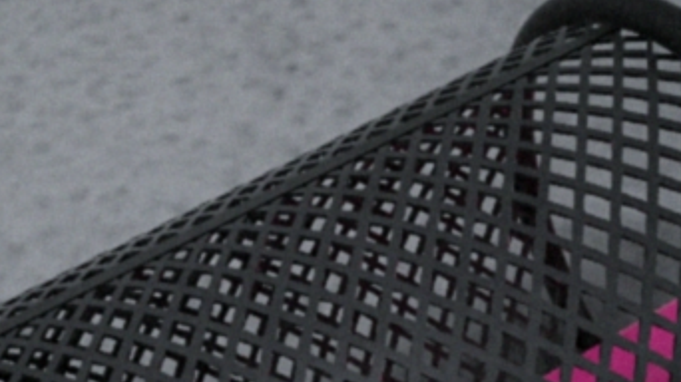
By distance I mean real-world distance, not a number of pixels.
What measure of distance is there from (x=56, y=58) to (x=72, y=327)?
7.02 inches

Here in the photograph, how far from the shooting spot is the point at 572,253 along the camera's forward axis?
145 millimetres

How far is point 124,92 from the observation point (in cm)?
30.4

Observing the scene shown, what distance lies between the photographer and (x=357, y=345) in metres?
0.140

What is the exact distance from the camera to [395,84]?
29.7cm

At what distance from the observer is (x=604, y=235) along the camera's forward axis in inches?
10.27

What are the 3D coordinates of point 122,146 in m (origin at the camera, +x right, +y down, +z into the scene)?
(-0.048, -0.010, 0.291)

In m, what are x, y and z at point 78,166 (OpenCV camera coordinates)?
(-0.057, -0.005, 0.287)

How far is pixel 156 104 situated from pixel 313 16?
0.147 ft

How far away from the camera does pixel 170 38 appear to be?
1.037ft

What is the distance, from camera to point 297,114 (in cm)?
29.3

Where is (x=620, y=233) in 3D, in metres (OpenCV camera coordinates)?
(0.030, 0.005, 0.146)

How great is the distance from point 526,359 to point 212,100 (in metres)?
0.171

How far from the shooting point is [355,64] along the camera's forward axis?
303 millimetres

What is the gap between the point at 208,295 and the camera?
0.478ft
